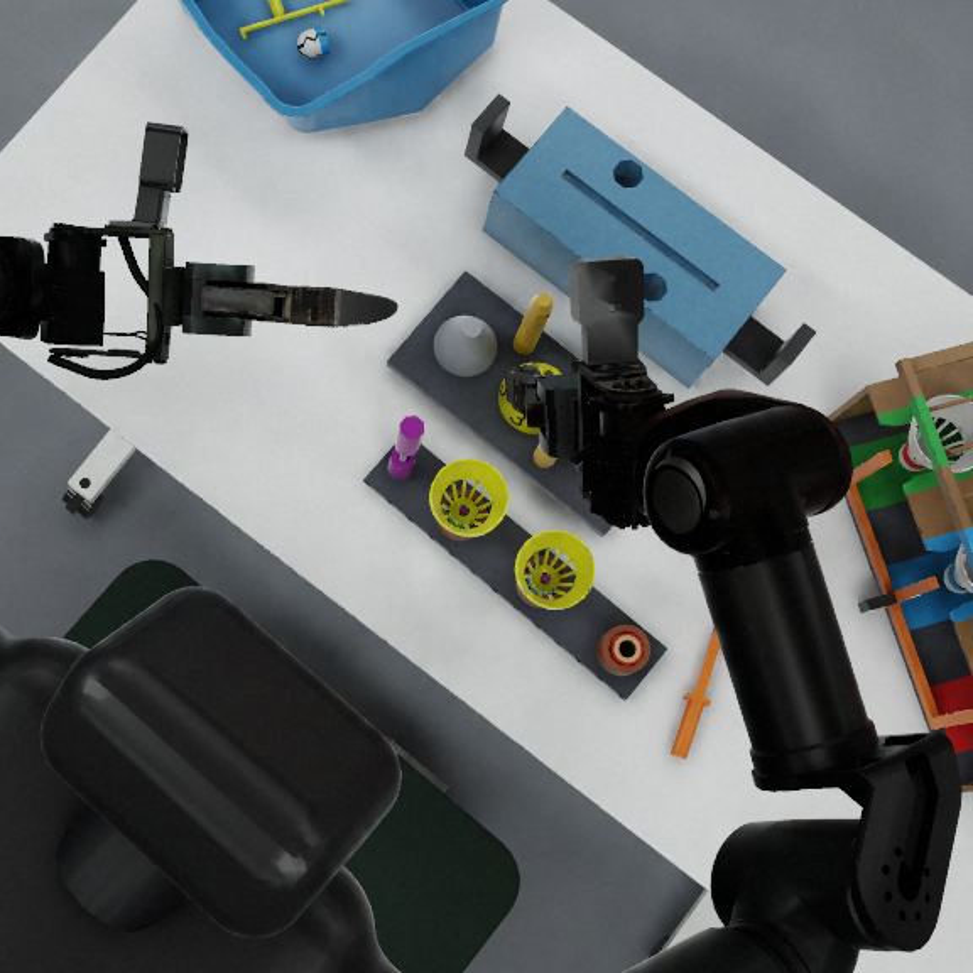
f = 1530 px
- What would you say the width of the yellow-green shuttlecock skirt at (578, 554) is?
- 0.07m
- Estimate how far the orange-brown rod at (686, 737) lies from the yellow-green shuttlecock skirt at (578, 554) in the physical scene.
- 0.19m
- Find the depth of the yellow-green shuttlecock skirt at (578, 554).
- 1.28m
